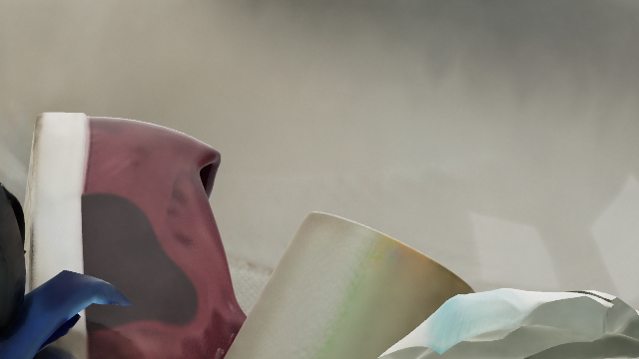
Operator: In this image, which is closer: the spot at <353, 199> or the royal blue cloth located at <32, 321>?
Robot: The royal blue cloth located at <32, 321>.
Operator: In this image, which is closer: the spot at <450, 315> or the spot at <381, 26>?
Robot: The spot at <450, 315>.
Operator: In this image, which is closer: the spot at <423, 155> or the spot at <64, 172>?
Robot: The spot at <64, 172>.
